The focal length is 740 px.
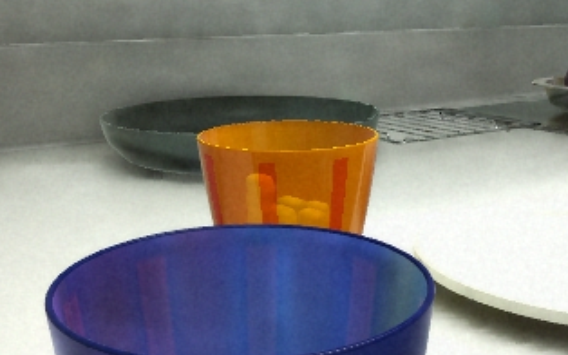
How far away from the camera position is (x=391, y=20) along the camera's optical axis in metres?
0.961

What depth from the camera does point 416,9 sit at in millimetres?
979

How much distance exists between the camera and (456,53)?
1.013 meters

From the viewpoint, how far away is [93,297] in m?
0.166

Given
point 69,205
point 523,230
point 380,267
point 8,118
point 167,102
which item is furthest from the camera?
point 167,102

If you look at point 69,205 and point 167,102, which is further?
point 167,102

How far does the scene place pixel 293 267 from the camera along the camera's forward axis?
188 mm

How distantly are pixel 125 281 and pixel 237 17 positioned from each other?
2.301 ft

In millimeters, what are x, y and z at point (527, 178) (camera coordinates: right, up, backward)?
(192, -1, -583)

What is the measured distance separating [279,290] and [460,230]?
0.785 ft

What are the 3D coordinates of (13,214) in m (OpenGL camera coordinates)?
(-0.183, -0.025, -0.504)

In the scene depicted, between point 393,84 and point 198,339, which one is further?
point 393,84

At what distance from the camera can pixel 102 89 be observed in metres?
0.766

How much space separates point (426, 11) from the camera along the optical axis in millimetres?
988

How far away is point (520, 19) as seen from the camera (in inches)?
42.63

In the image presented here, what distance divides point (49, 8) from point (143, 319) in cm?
62.5

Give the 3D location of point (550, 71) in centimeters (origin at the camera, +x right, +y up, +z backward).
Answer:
(40.3, 16.0, -112.0)

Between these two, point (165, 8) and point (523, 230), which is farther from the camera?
point (165, 8)

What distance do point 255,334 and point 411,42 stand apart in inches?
32.46

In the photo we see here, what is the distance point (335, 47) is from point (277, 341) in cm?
74.7

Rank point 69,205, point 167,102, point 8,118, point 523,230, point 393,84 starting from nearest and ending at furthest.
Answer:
point 523,230 < point 69,205 < point 8,118 < point 167,102 < point 393,84

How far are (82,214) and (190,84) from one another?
0.342 metres

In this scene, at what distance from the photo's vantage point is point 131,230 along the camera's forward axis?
1.514 ft
